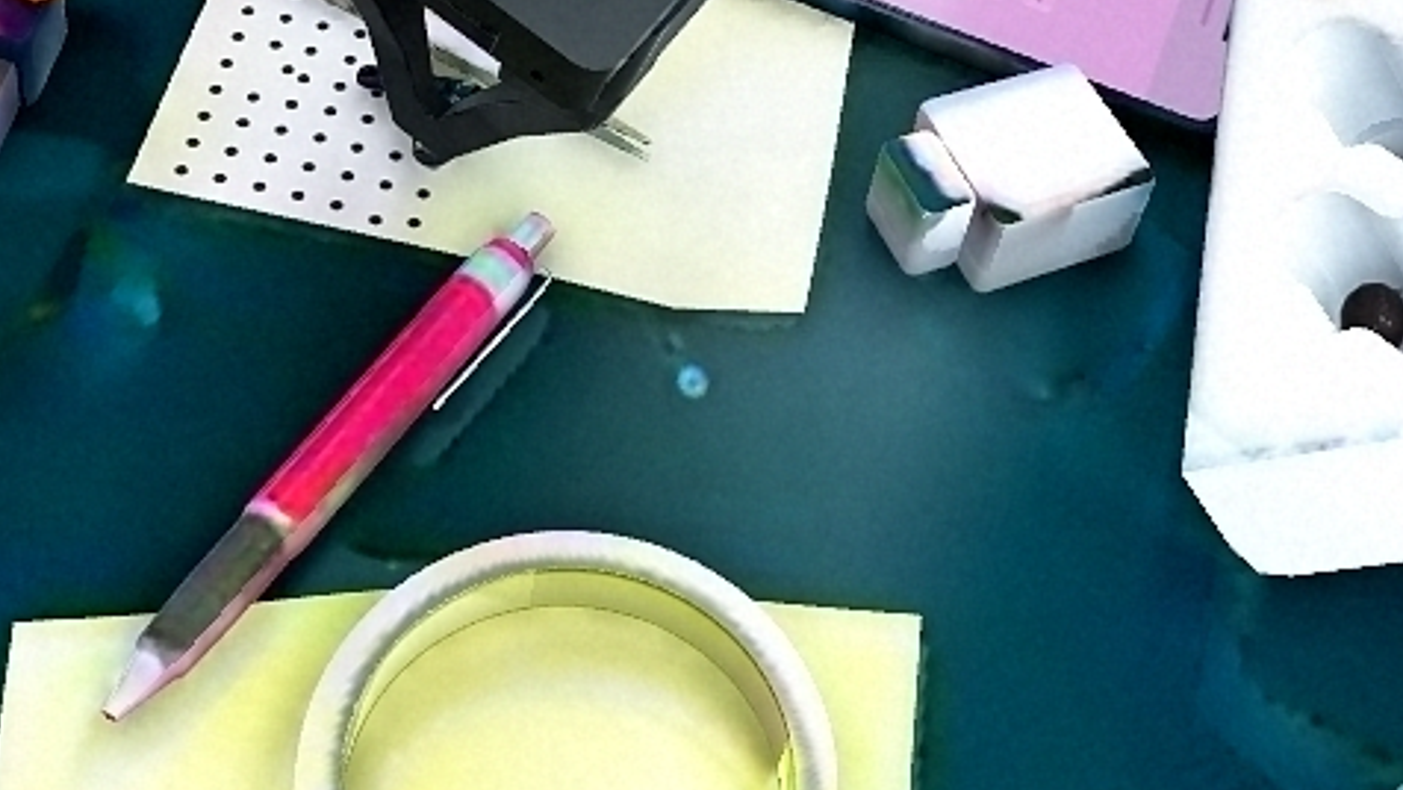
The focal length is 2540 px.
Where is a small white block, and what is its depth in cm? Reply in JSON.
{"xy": [1036, 148], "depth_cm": 54.6}
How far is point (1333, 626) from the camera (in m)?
0.510
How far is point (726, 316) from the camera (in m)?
0.536
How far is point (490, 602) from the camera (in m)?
0.473
